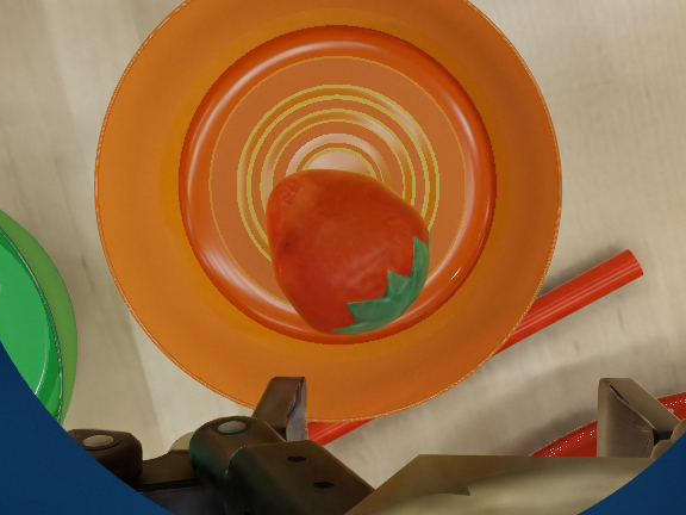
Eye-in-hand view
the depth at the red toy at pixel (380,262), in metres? 0.235 metres.
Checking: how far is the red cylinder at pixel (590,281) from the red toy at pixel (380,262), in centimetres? 7.4 centimetres.
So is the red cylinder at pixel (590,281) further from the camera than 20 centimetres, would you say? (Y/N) Y.
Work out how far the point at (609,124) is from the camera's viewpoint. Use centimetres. 27.3 centimetres.
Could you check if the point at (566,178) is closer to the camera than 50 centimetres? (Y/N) Y.
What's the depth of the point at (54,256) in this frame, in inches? 11.3 inches.
